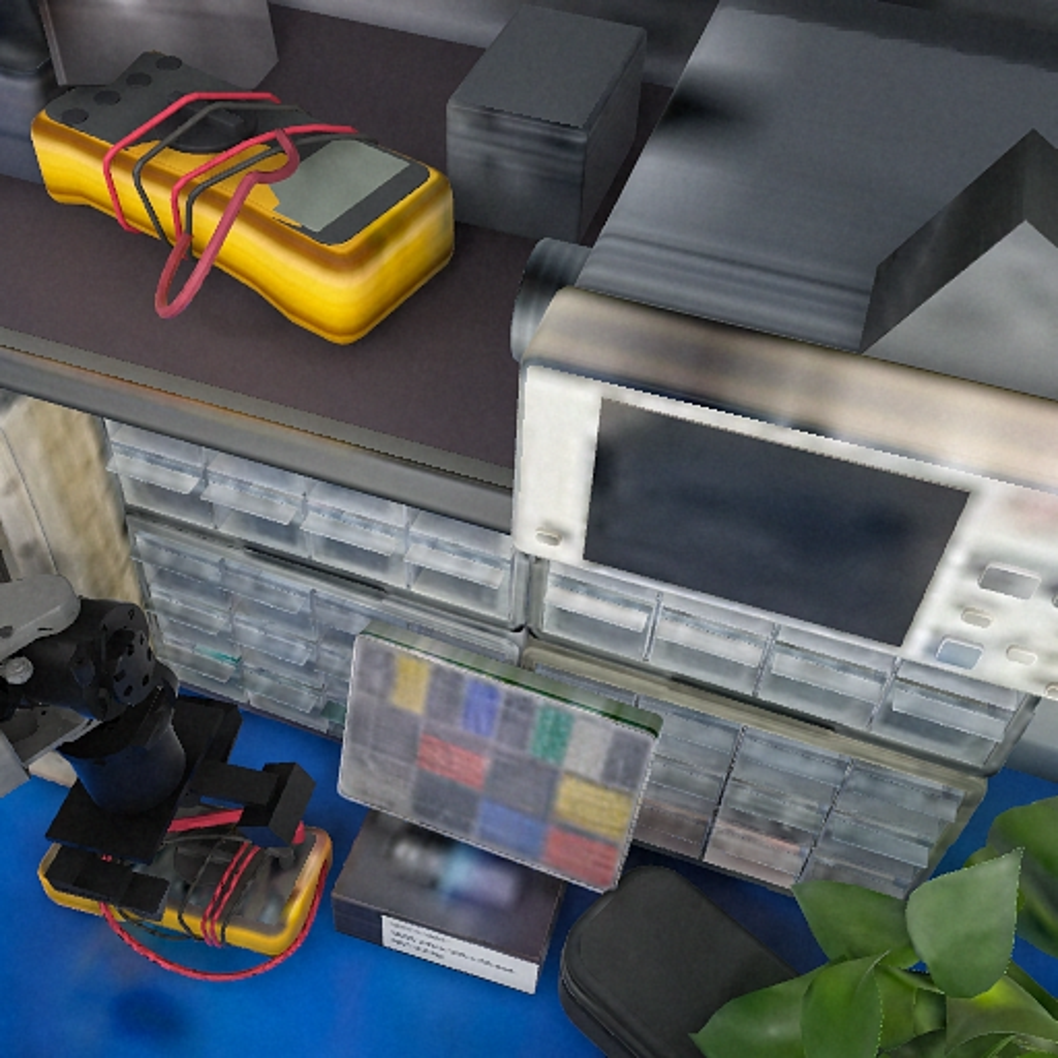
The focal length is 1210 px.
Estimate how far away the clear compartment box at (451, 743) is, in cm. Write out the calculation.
True size ≈ 19.5 cm
Edge pixels: (347, 708), (640, 807)
Apparent size = √((640 − 347)² + (807 − 708)²) = 309 px
Depth = focal length × true size ÷ apparent size = 1210 × 19.5 ÷ 309 = 76.4 cm
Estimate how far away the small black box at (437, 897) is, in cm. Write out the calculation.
True size ≈ 14.1 cm
Edge pixels: (343, 866), (551, 936)
Apparent size = √((551 − 343)² + (936 − 866)²) = 219 px
Depth = focal length × true size ÷ apparent size = 1210 × 14.1 ÷ 219 = 77.9 cm
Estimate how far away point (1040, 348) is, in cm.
34.5
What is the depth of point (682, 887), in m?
0.77
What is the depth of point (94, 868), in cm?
69.7
